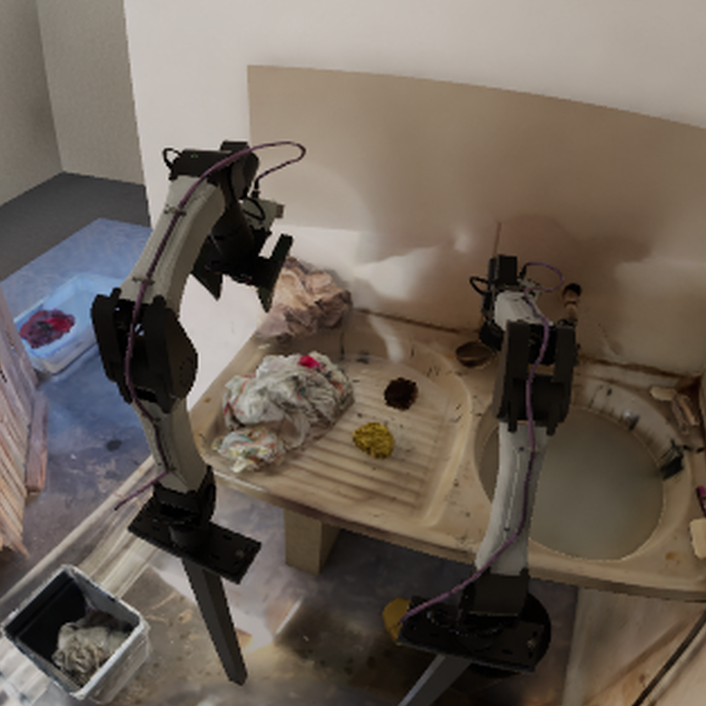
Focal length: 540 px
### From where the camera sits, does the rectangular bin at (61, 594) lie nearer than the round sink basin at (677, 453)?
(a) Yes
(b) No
b

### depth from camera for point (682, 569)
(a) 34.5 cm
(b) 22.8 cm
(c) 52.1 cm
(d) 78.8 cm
d

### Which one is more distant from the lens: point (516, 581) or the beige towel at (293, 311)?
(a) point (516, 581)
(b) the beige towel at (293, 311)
b

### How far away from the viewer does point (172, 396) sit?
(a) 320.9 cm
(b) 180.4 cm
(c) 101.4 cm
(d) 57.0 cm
d

